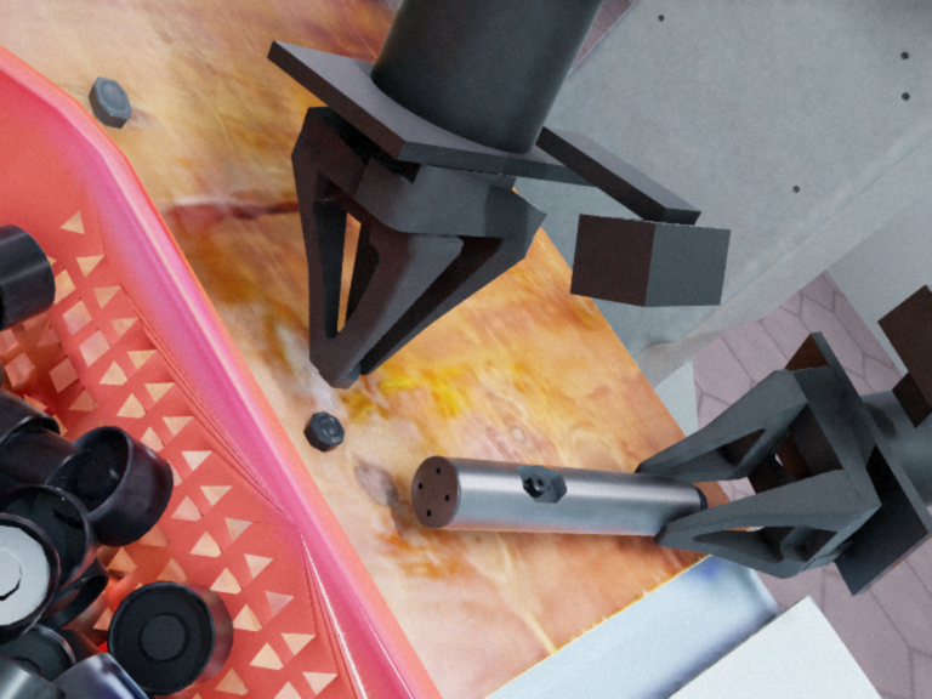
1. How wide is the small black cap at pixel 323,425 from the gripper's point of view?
1.5 centimeters
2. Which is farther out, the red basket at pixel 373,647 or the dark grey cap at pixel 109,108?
the dark grey cap
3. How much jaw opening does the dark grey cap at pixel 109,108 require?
2.0 centimeters
